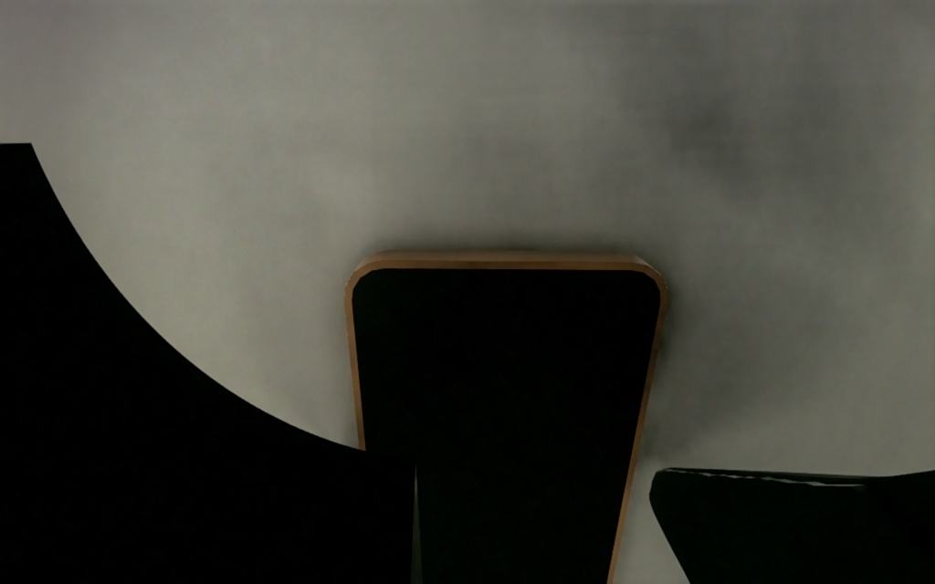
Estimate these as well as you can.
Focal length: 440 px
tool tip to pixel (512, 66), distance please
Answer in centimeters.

9.6

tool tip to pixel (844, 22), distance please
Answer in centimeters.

12.6

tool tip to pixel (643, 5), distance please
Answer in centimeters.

11.1

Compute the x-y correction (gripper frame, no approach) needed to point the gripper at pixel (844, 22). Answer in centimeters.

right: 7.0, up: 10.4

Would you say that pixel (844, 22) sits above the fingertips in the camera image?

yes

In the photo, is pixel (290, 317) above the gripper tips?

yes

